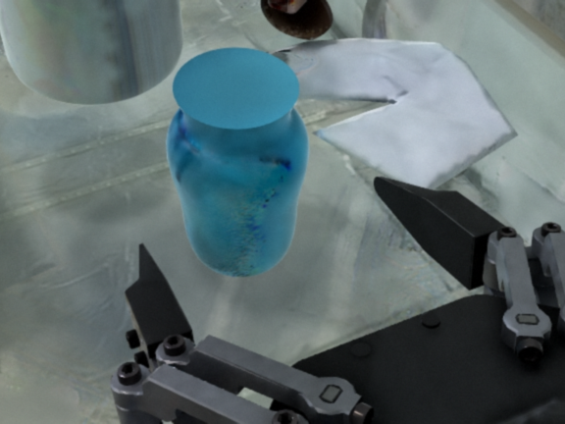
Q1. Please tell me the depth of the small blue jar near [219, 185] as seen from the camera.
A1. ~0.252 meters

Q2. i need the depth for the white rag near [424, 138]
A2. ~0.358 meters

Q3. Given 0.072 meters, is the surface at [376, 402] nearer the camera than that? True or false?
A3. false

Q4. depth from camera for the surface at [385, 340]
A4. ~0.174 meters

Q5. Now determine: the surface at [231, 238] or the surface at [162, 317], which is farther from the camera?
A5. the surface at [231, 238]

Q6. I'd like the distance from the camera to the surface at [372, 399].
A6. ~0.158 meters

Q7. Depth to the surface at [190, 336], please.
A7. ~0.186 meters

